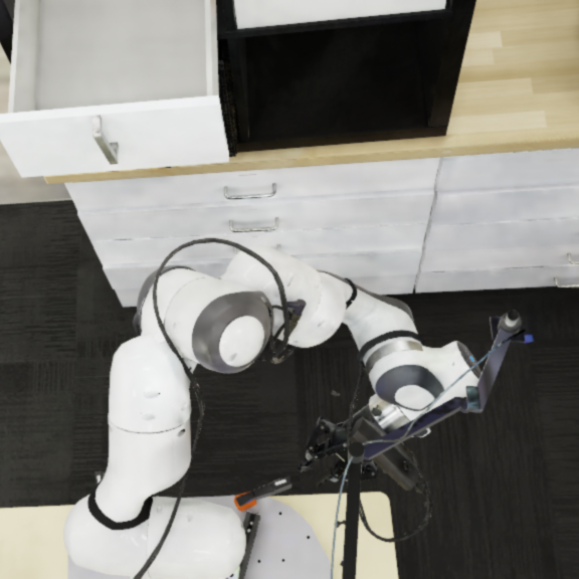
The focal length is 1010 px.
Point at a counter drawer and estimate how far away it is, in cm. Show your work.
Location: (154, 225)
Edges: (83, 227), (432, 205)
Span in the image = √((432 - 83)² + (227 - 205)²) = 350 px
Physical span ≈ 76.0 cm
Depth = focal length × physical span / span in the image = 1010 × 76.0 / 350 = 219.3 cm
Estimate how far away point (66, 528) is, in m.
1.417
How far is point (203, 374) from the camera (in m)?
2.745
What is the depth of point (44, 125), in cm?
145.4
